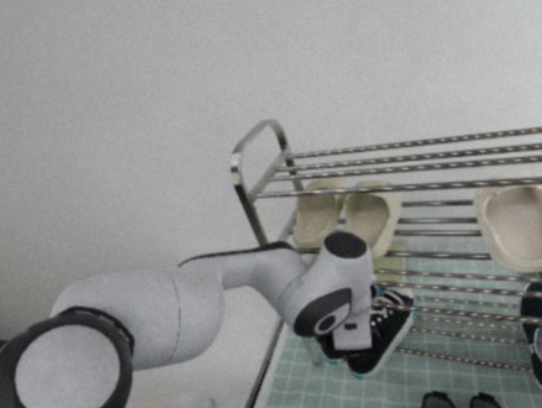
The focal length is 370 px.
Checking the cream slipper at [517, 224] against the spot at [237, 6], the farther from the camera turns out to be the spot at [237, 6].
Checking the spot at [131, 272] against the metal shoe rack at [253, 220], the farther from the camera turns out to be the metal shoe rack at [253, 220].
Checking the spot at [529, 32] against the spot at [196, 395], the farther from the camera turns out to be the spot at [196, 395].
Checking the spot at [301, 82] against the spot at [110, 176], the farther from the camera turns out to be the spot at [110, 176].
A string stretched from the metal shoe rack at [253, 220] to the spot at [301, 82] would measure 46.3 centimetres.
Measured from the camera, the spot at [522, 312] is 78.9 centimetres away.
